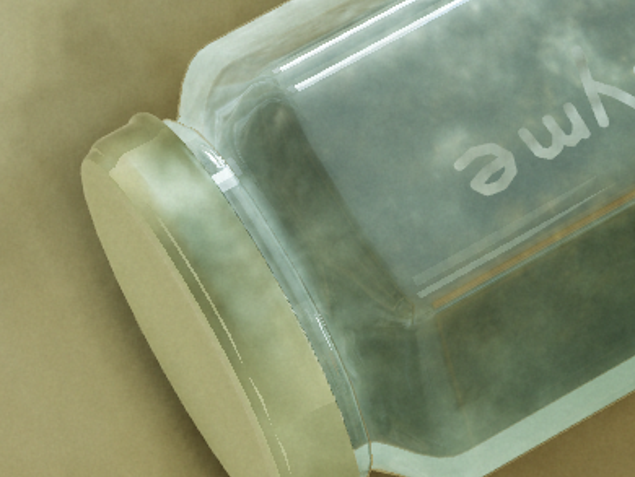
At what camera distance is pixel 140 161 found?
385 millimetres

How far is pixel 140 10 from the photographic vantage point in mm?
447

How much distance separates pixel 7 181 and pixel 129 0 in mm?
31

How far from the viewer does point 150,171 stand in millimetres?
383

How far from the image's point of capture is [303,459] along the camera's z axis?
1.253ft

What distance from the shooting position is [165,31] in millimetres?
446

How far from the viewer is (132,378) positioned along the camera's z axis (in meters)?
0.430

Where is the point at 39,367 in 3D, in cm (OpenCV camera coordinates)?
(-3.7, 1.7, 43.0)

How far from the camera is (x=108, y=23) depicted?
0.446 m

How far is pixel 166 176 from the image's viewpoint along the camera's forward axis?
38.2 cm

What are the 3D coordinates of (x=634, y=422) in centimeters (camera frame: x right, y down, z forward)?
(4.2, 2.5, 43.2)

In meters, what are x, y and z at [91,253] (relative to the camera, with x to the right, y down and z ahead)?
(-0.031, 0.002, 0.436)

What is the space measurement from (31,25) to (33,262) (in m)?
0.035

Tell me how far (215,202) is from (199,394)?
1.65 inches

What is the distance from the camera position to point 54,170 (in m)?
0.439
